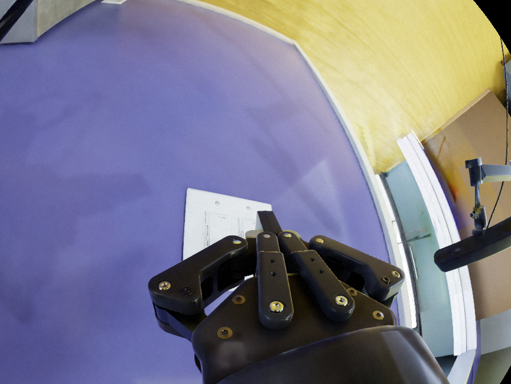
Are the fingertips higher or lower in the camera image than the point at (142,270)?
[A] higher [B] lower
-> A
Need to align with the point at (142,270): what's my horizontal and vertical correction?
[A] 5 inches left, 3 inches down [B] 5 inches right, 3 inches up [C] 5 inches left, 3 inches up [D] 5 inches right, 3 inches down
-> A
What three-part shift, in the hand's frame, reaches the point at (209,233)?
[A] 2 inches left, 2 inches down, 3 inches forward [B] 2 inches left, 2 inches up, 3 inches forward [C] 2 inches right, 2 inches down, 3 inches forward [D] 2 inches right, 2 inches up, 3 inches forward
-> A
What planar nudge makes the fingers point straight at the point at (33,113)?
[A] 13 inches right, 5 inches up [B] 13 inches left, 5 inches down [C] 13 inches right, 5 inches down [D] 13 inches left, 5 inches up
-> D
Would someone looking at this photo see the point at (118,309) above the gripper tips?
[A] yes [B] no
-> B
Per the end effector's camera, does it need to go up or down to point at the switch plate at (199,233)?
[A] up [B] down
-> B
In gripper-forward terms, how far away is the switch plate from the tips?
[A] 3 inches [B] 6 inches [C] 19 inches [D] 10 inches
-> A
